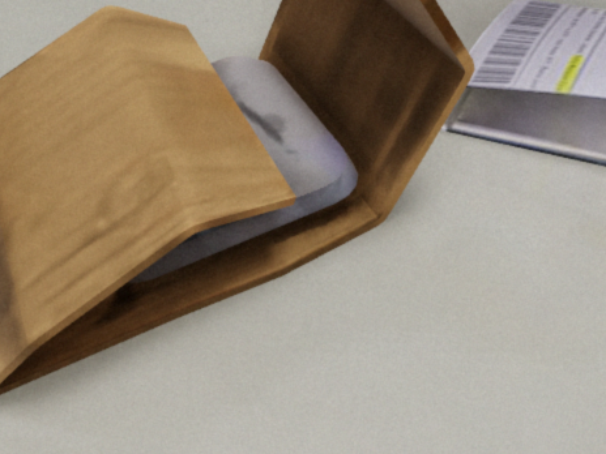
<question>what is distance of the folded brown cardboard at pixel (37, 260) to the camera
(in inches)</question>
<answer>7.0 in</answer>
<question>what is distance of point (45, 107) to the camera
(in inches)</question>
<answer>8.5 in</answer>
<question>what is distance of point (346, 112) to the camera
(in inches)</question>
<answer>8.9 in</answer>
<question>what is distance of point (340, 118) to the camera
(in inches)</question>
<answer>9.0 in</answer>
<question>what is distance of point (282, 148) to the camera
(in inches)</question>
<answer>8.0 in</answer>
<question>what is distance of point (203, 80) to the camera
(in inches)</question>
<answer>8.7 in</answer>
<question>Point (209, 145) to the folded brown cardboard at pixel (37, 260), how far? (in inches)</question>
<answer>2.4 in</answer>
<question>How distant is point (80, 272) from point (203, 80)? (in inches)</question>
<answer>3.4 in</answer>
